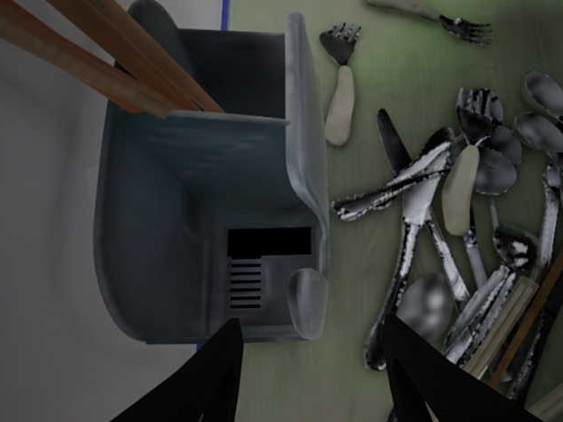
Q: please estimate depth for the fork at (345, 107)
(Unit: centimeters)
A: 28.1 centimetres
Q: please estimate depth for the spoon at (534, 90)
(Unit: centimeters)
A: 29.4 centimetres
Q: please estimate depth for the spot at pixel (194, 142)
(Unit: centimeters)
A: 12.9 centimetres
